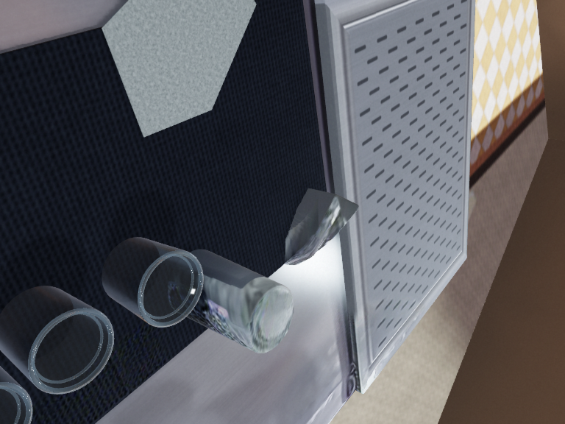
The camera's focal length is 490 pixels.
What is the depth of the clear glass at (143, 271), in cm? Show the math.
Physical size ≈ 11.2 cm
Edge pixels: (112, 250), (195, 305)
Size in the image = √((195 − 112)² + (305 − 250)²) = 100 px
Distance from the camera = focal length × physical size / size in the image = 490 × 11.2 / 100 = 54.9 cm
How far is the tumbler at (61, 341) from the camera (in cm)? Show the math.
Physical size ≈ 11.1 cm
Edge pixels: (16, 296), (96, 376)
Size in the image = √((96 − 16)² + (376 − 296)²) = 113 px
Distance from the camera = focal length × physical size / size in the image = 490 × 11.1 / 113 = 48.1 cm
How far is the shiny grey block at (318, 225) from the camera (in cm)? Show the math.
Physical size ≈ 12.3 cm
Edge pixels: (300, 262), (335, 193)
Size in the image = √((335 − 300)² + (262 − 193)²) = 77 px
Distance from the camera = focal length × physical size / size in the image = 490 × 12.3 / 77 = 78.3 cm
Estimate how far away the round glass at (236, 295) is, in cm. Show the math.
Physical size ≈ 8.5 cm
Edge pixels: (219, 334), (249, 269)
Size in the image = √((249 − 219)² + (334 − 269)²) = 72 px
Distance from the camera = focal length × physical size / size in the image = 490 × 8.5 / 72 = 57.8 cm
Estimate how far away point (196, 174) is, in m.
0.636
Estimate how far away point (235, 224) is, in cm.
71.1
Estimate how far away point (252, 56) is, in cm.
66.9
